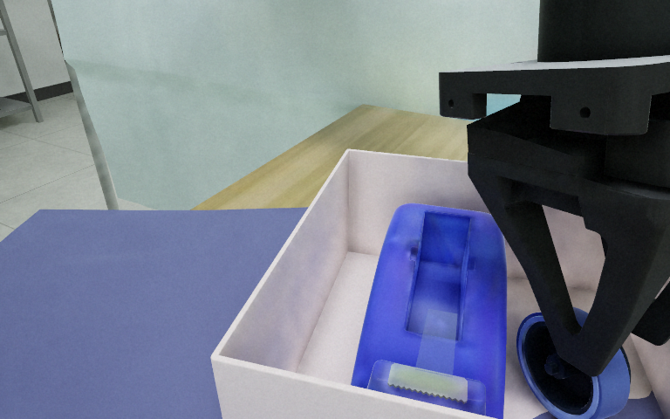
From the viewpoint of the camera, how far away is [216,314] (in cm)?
22.6

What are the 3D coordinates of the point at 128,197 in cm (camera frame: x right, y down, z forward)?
(-44.0, -2.5, 95.3)

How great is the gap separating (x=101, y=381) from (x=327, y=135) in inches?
12.60

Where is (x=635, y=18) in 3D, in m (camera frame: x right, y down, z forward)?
(0.071, -0.045, 0.105)

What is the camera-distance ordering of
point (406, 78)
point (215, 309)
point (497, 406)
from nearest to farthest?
point (497, 406)
point (215, 309)
point (406, 78)

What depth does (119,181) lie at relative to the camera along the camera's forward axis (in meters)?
0.942

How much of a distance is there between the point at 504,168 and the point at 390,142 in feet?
1.013

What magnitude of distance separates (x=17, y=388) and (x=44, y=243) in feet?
0.415

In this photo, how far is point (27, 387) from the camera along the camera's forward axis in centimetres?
18.3

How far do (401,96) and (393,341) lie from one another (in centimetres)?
40.5

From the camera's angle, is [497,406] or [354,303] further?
[354,303]

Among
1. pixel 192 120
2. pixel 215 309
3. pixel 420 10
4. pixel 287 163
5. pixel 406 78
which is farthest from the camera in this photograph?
pixel 192 120

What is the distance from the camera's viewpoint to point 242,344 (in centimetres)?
13.3

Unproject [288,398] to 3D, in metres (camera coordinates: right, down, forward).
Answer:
(-0.012, 0.049, 0.116)

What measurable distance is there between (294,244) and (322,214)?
37 millimetres

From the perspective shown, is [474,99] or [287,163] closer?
[474,99]

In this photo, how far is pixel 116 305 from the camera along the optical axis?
231mm

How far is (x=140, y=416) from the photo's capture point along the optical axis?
0.565ft

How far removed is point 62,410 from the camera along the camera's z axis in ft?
0.568

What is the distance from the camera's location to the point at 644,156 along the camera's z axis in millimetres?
102

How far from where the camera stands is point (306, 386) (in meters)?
0.111

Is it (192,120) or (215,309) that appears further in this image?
(192,120)

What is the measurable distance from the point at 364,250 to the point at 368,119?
267 millimetres
